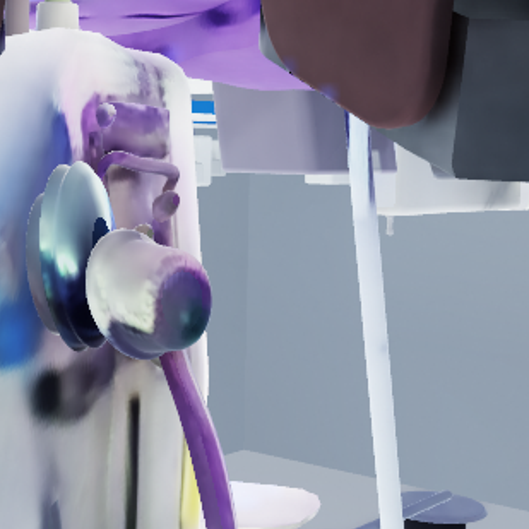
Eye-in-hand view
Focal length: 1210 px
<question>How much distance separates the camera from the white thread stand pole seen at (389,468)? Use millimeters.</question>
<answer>~1031 millimeters</answer>
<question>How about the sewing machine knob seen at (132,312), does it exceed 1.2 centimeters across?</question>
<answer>yes</answer>
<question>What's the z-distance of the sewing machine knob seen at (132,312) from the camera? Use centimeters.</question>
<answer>~23.1 centimeters</answer>
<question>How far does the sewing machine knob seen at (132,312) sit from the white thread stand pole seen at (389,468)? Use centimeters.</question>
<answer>~85.4 centimeters</answer>
